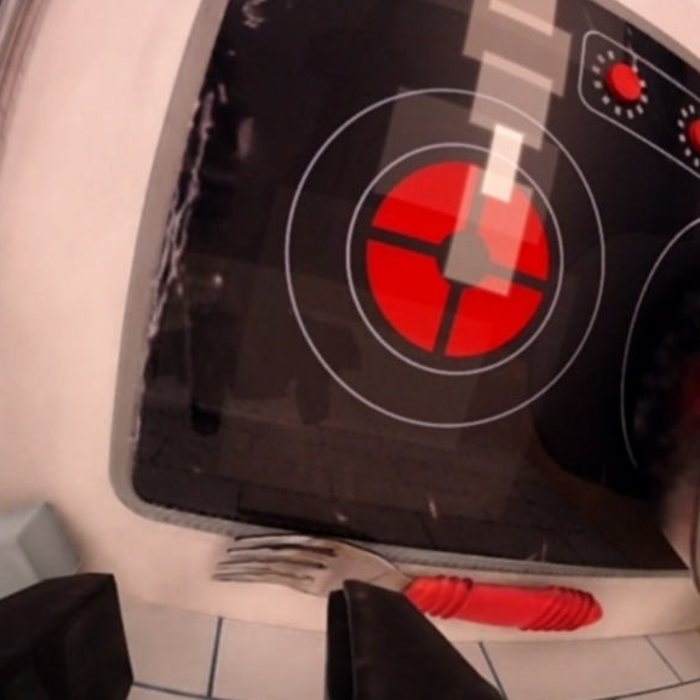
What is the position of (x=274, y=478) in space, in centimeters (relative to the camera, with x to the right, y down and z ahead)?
(-2.1, 3.5, 12.6)

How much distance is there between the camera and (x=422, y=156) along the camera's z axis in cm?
11.4

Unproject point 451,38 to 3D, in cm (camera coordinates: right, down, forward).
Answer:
(2.8, -8.4, 10.8)

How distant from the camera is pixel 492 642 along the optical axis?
0.156 metres

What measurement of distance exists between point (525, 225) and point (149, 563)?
0.150 meters

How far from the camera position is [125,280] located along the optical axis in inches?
4.50

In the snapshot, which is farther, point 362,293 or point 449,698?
point 362,293

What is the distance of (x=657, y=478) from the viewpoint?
11.2cm

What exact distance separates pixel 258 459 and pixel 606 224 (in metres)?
0.120

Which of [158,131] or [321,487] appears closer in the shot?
[158,131]

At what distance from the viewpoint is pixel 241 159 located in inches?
4.27

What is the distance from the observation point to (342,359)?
122 mm

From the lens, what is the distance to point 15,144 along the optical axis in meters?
0.102

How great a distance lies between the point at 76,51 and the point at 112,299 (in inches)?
2.88

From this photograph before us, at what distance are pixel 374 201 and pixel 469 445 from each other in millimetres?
71

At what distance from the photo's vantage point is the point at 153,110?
0.349 ft
